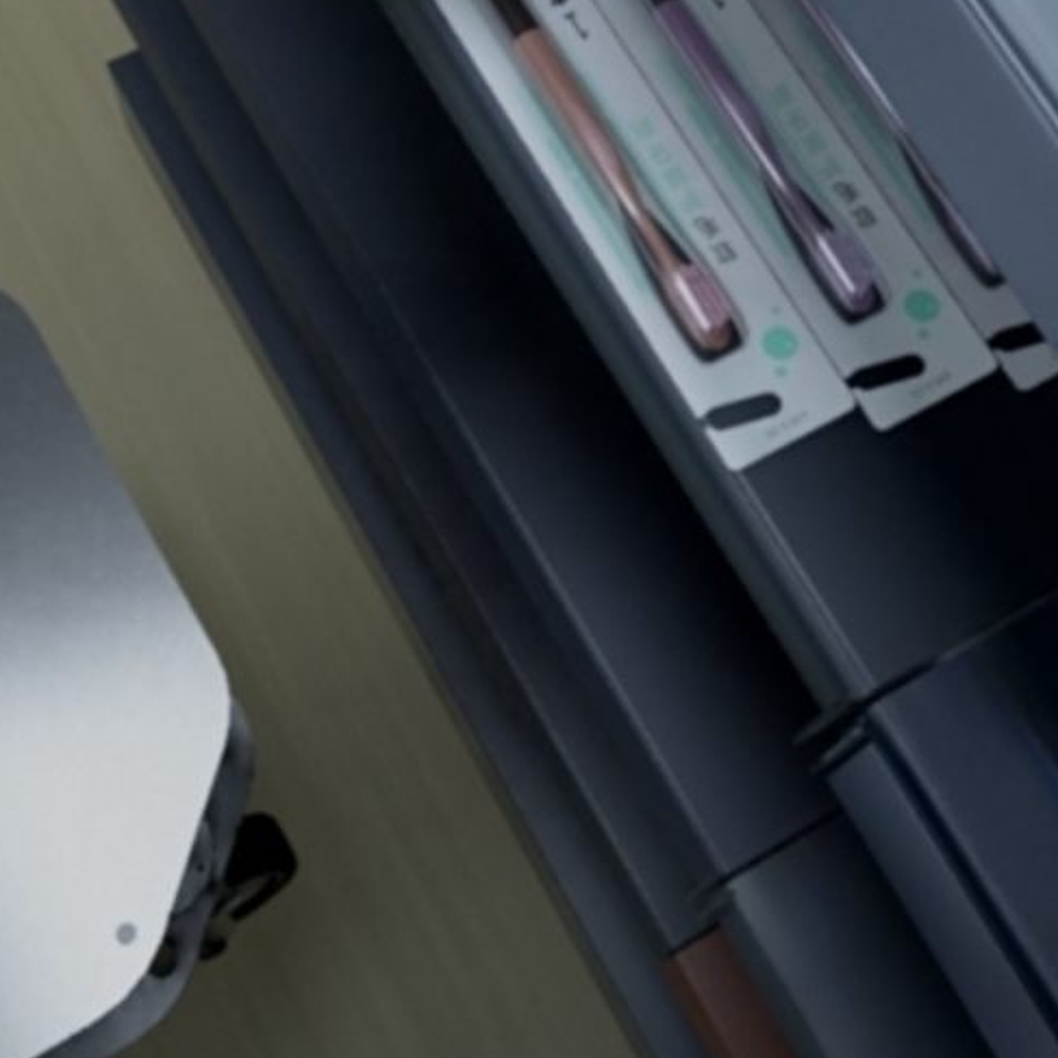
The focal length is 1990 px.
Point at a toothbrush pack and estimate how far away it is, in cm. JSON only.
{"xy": [563, 94], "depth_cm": 71.8}
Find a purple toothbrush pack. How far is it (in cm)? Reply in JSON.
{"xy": [833, 248], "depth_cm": 70.0}
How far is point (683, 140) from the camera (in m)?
0.731
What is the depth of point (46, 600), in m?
1.217
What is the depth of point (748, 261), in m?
0.713
